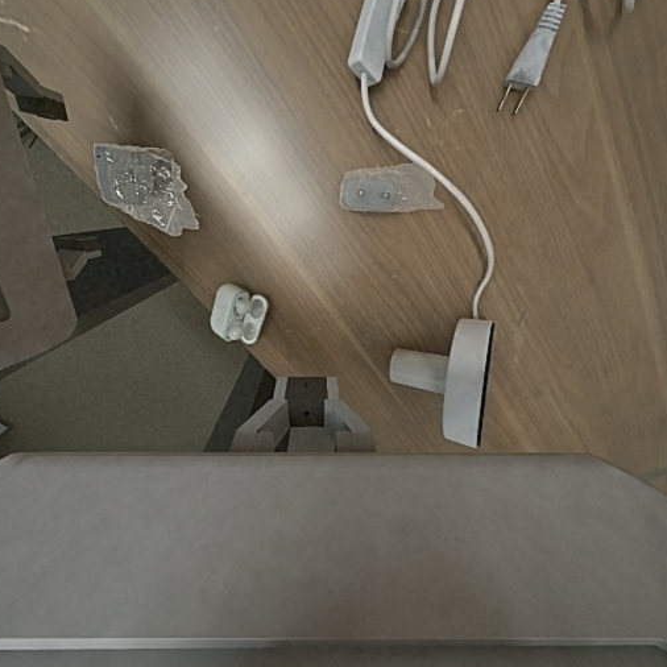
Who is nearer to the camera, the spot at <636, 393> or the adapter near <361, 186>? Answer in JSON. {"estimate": "adapter near <361, 186>"}
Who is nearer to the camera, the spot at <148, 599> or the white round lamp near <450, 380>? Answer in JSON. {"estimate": "spot at <148, 599>"}
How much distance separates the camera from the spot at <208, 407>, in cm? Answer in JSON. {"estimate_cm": 147.3}
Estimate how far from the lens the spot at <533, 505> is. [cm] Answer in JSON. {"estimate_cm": 7.4}
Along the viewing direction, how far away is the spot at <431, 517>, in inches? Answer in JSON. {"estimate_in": 2.7}
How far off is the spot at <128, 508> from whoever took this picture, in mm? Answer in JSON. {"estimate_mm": 65}
